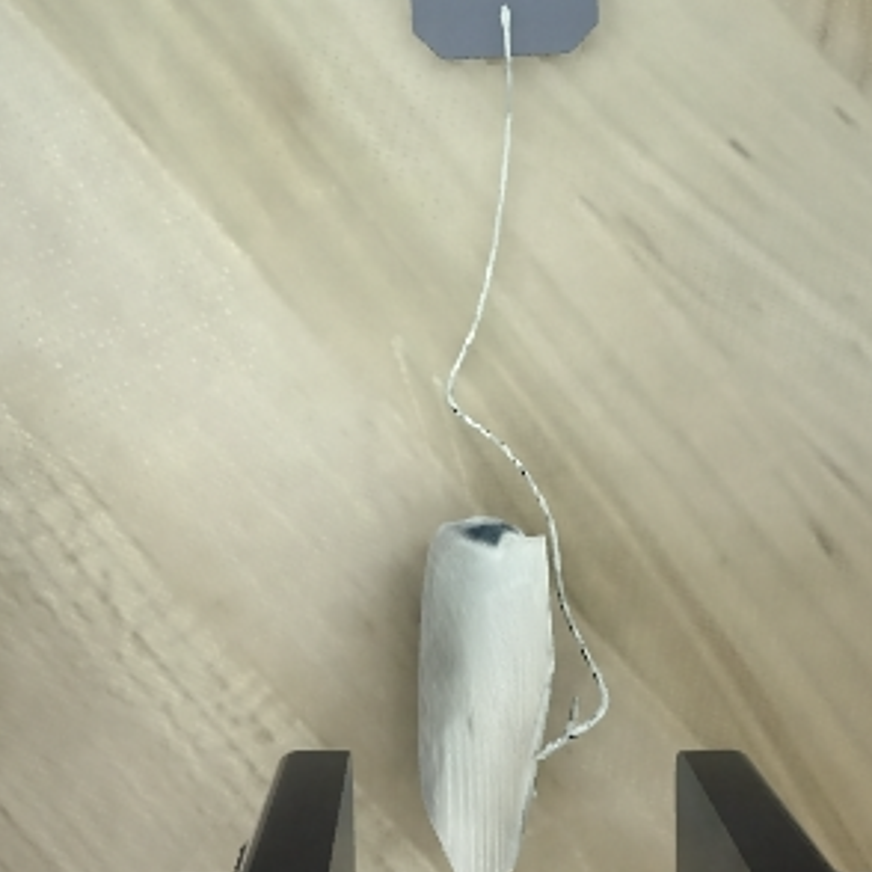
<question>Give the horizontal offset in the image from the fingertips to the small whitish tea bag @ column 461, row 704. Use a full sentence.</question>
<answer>The left-right offset of the small whitish tea bag @ column 461, row 704 with respect to the end effector is 0.5 centimetres left.</answer>
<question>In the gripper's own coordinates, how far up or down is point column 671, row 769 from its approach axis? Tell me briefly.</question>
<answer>Move the gripper 1.3 centimetres down.</answer>
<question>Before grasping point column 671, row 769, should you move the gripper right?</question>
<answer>yes</answer>
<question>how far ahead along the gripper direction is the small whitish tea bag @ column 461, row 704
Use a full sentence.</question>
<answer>Counting only the direction the gripper points, the small whitish tea bag @ column 461, row 704 is ahead of the jaw tips by 3.7 centimetres.</answer>
